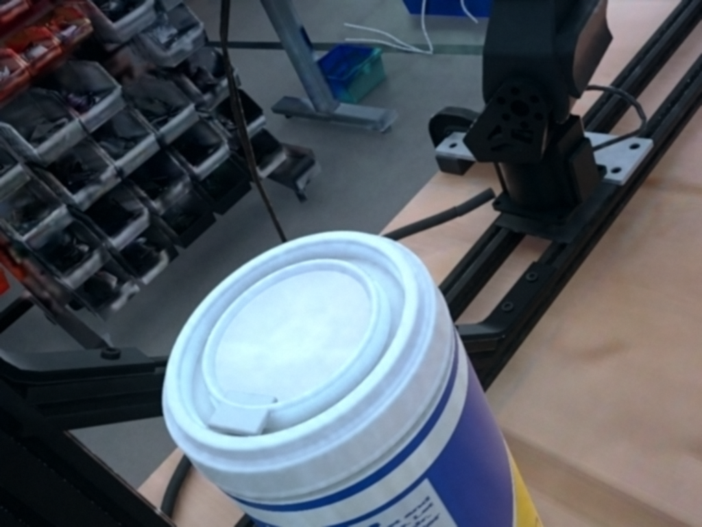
Give the depth of the point at column 588, row 191 relative to the camera. Give it in mm.
483 millimeters
Estimate the distance between the camera and the point at column 490, row 495. Give it in mm.
269 millimeters
farther from camera: the point at column 576, row 405 or the point at column 70, row 494?
the point at column 576, row 405
What distance is the point at column 697, row 344 from the camera at (mm)?
416 millimeters
